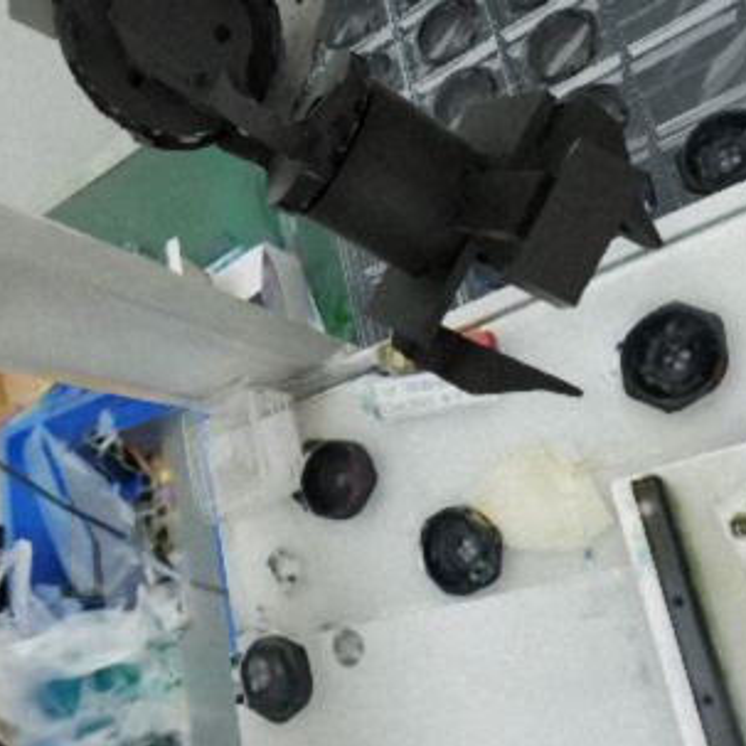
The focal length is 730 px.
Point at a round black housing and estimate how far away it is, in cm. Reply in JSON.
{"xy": [693, 345], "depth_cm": 36.2}
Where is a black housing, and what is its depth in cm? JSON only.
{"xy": [449, 545], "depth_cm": 41.6}
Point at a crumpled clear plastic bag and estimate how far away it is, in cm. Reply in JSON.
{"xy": [72, 665], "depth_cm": 64.8}
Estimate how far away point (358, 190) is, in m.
0.26
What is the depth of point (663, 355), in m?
0.37
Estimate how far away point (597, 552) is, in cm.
37.8
